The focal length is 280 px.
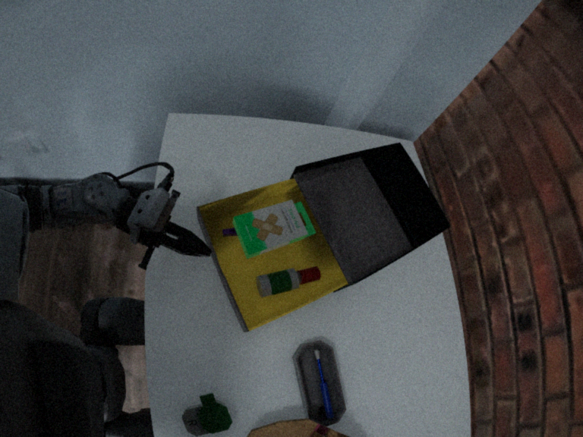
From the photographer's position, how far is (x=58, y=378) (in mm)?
115

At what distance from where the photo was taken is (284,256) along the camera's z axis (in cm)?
45.1

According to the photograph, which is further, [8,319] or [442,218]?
[442,218]

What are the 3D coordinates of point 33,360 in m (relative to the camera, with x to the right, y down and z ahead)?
(-0.156, 0.086, 0.100)

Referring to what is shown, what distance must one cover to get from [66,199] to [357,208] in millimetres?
440

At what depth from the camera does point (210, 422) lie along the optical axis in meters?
0.301

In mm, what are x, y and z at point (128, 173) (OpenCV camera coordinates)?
(-256, -71, 381)

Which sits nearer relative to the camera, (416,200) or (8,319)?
(8,319)

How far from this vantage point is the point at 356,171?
0.491 m

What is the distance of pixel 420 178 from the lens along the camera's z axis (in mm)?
516

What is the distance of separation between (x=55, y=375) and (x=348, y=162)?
0.504m

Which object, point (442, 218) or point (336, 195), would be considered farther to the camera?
point (442, 218)

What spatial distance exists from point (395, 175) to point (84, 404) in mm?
574

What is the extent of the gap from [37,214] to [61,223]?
3.8cm

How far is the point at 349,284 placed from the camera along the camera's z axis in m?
0.398

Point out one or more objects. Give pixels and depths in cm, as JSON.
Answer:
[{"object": "bottle", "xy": [287, 276], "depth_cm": 40.4}, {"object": "blue-handled utensil", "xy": [327, 402], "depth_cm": 35.9}, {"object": "cap", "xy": [310, 273], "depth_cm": 42.1}]

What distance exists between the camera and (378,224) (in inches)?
17.96

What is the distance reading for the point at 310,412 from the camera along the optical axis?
356mm
